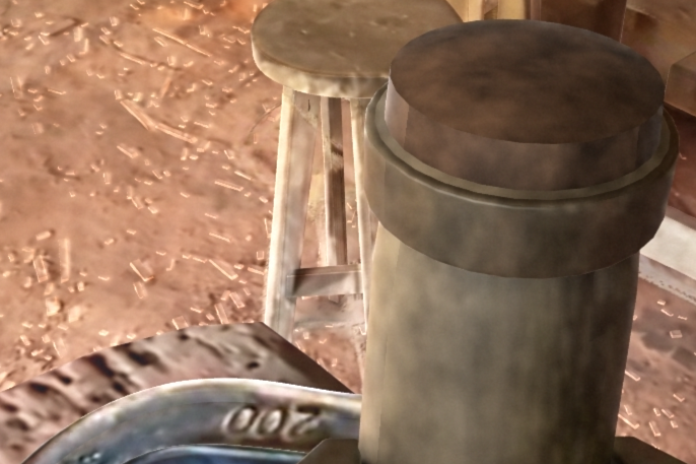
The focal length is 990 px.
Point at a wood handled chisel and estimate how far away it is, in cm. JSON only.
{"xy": [515, 212], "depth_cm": 7.2}
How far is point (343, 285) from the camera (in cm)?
119.8
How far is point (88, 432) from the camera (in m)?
0.366
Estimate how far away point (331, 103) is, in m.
1.223
